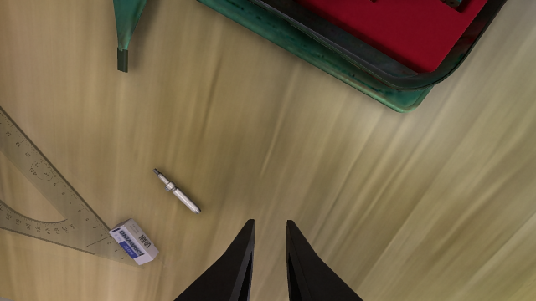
If we only count the gripper's forward direction, how far is the clear set square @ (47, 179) from the fingertips, in cm? A rough figure will do.
Answer:
6
how far from pixel (471, 250) are the gripper tips right now
Measure in cm. A rough figure will do.
Answer:
19
In the wrist camera's image, what's the vertical gap between the white eraser and the gripper's pointing direction, in cm? A rough figure will do. Count down as positive.
Answer:
+7
